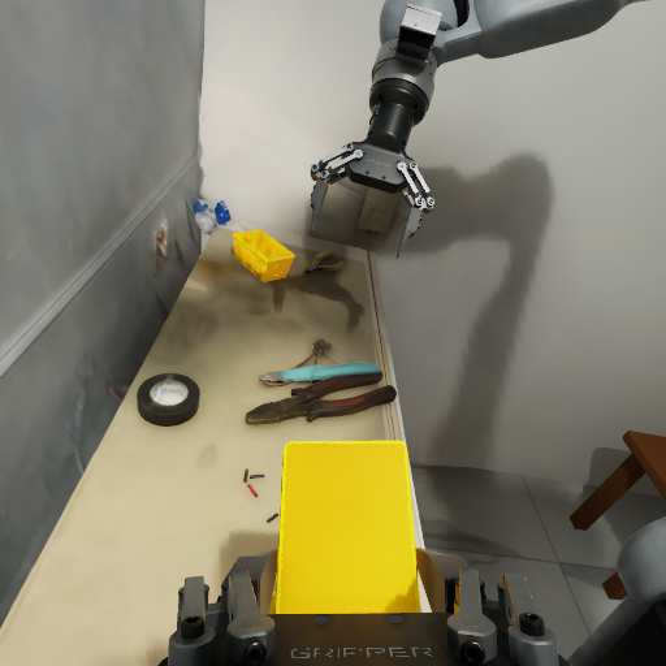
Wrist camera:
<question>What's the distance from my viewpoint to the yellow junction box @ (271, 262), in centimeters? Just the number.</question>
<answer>75.7</answer>
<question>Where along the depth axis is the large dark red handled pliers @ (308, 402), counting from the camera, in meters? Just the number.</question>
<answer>0.560</answer>
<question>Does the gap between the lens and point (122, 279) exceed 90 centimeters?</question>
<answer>No.</answer>
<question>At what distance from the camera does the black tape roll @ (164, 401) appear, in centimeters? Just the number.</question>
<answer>51.1</answer>
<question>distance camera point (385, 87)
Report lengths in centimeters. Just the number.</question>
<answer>50.8</answer>
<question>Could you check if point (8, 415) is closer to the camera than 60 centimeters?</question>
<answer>Yes.</answer>
